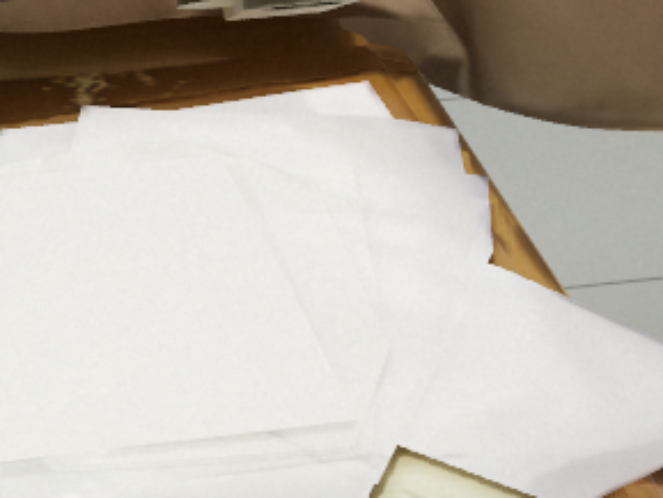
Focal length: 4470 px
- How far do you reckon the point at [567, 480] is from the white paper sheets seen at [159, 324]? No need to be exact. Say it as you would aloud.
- Twenty-three centimetres.
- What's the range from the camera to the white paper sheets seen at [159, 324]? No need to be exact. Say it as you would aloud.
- Two hundred twenty-three centimetres.
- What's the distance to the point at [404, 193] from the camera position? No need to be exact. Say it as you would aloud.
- Two hundred thirty-eight centimetres.
